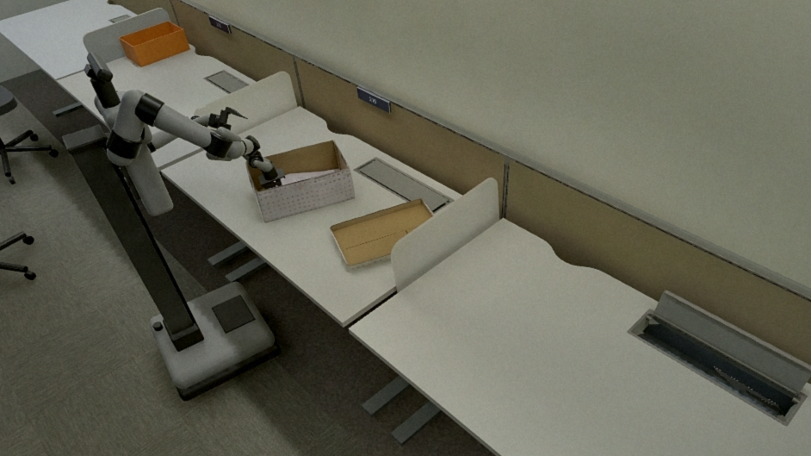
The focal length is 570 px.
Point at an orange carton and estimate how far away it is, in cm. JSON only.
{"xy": [171, 40], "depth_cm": 352.8}
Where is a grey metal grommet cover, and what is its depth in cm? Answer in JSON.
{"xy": [397, 184], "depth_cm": 248.5}
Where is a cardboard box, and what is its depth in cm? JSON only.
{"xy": [342, 183], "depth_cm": 235.8}
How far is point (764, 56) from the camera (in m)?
1.368
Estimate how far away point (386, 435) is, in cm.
247.2
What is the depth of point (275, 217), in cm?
234.7
